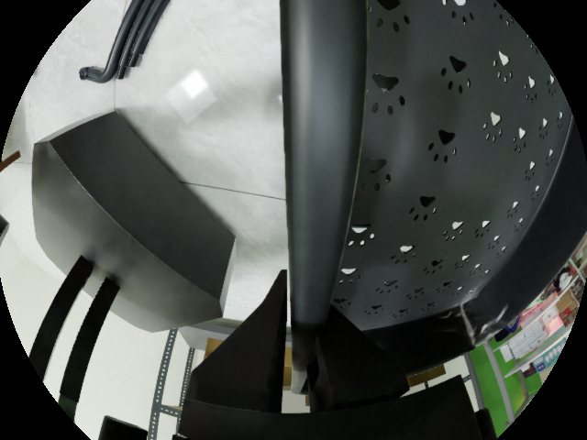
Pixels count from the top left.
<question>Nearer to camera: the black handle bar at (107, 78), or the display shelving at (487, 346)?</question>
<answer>The black handle bar</answer>
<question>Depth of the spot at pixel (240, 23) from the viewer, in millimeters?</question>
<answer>About 265 millimeters</answer>
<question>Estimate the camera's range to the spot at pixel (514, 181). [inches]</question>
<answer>About 4.3 inches</answer>
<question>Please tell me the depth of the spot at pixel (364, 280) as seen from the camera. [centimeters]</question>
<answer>About 17.7 centimeters</answer>
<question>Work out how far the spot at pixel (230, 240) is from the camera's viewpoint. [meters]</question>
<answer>About 0.535 meters</answer>
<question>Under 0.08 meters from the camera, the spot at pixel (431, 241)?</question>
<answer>No</answer>
